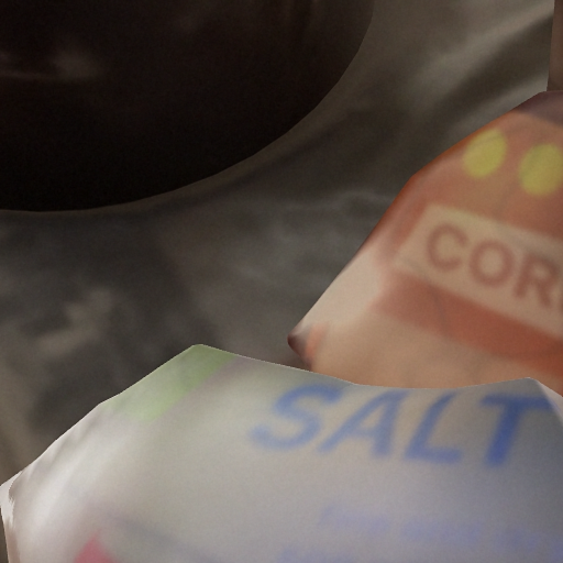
Q1. The spot at (536, 560) and the spot at (68, 25): which one is nearer to the camera?
A1. The spot at (536, 560).

Q2. I want to know how far the spot at (315, 59) is from the camera.
A2. Looks like 38.9 cm.

Q3. Quick check: how far is the spot at (461, 222) from the spot at (315, 59)?
A3. Best guess: 9.7 cm.

Q4. What depth would a depth sensor at the camera report for the spot at (461, 222)?
A4. 31.6 cm from the camera.

Q5. Depth estimate for the spot at (459, 252), please.
A5. Maybe 31.3 cm.

Q6. What distance is there between the spot at (459, 252) and the spot at (68, 25)?
A6. I'd say 11.4 cm.

Q7. Is the spot at (556, 61) out past 20 cm from the camera?
A7. Yep

